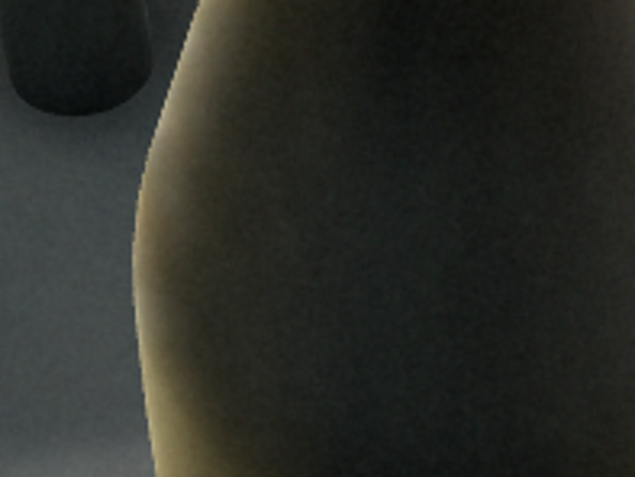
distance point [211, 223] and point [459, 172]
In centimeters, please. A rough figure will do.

about 1 cm

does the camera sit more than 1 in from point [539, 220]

yes

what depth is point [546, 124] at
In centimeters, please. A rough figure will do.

about 7 cm

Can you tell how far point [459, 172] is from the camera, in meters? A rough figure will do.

about 0.07 m

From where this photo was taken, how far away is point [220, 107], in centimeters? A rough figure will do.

about 7 cm

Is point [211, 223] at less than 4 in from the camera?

yes

